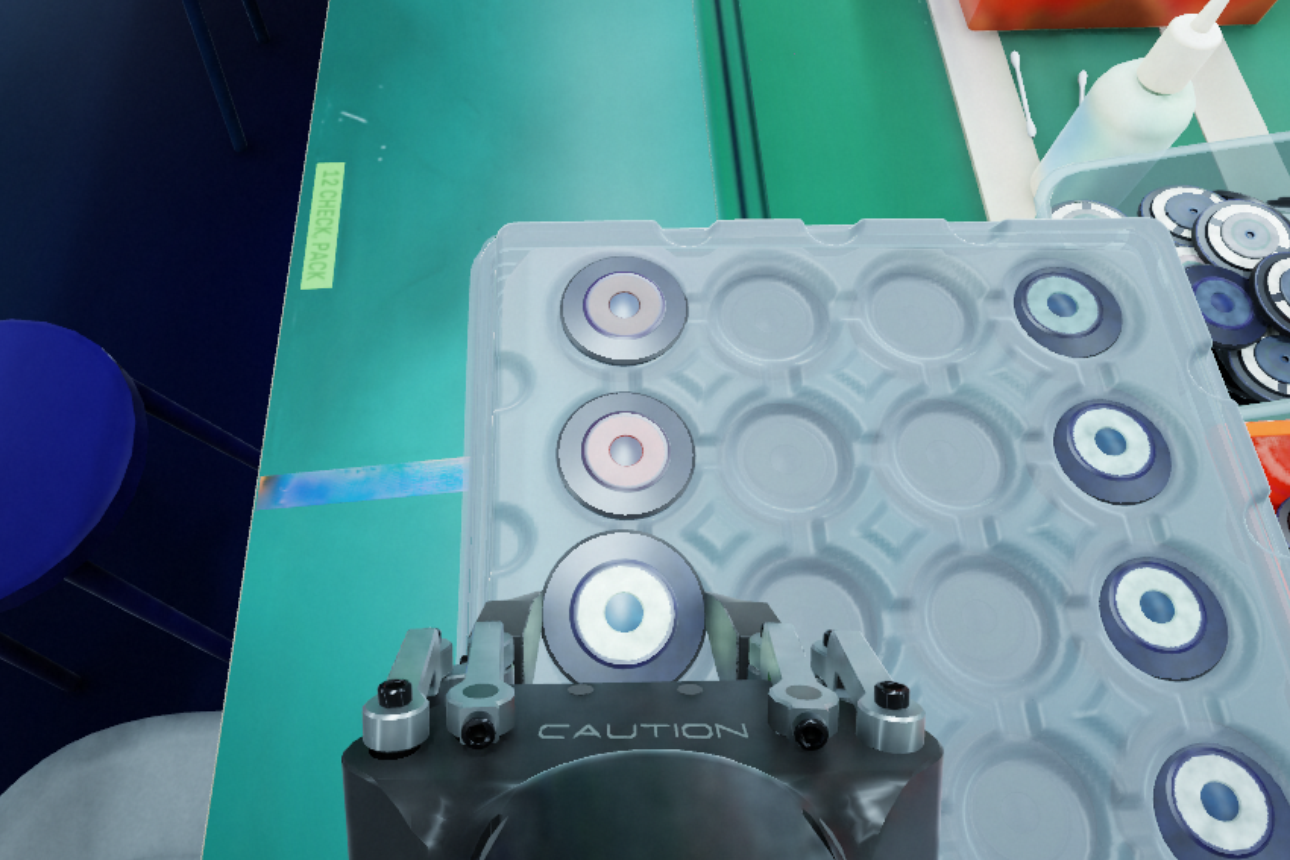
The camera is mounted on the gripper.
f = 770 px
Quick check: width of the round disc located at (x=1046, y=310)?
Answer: Best guess: 4.3 cm.
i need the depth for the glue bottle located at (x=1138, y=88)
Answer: Estimated at 40.4 cm.
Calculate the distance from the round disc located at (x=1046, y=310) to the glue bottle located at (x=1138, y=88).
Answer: They're about 19.5 cm apart.
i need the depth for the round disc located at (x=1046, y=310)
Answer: Close to 31.0 cm.
